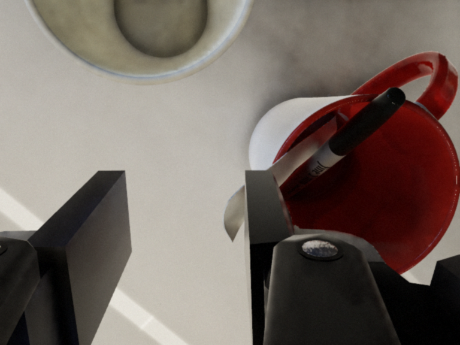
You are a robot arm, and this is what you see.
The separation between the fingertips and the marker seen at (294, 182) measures 164 millimetres.
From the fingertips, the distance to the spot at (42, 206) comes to 224 millimetres.
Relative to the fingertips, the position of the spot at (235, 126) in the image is higher.
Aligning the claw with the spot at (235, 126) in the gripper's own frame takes 13 millimetres right and 14 millimetres down.
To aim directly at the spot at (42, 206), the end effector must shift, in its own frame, down.
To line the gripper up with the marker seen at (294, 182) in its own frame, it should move 49 millimetres right and 43 millimetres down.
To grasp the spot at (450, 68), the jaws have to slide right.
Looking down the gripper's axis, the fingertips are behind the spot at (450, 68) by 115 millimetres.
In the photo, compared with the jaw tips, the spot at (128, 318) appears lower.
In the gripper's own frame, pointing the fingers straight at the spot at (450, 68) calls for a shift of 117 millimetres right and 28 millimetres up.
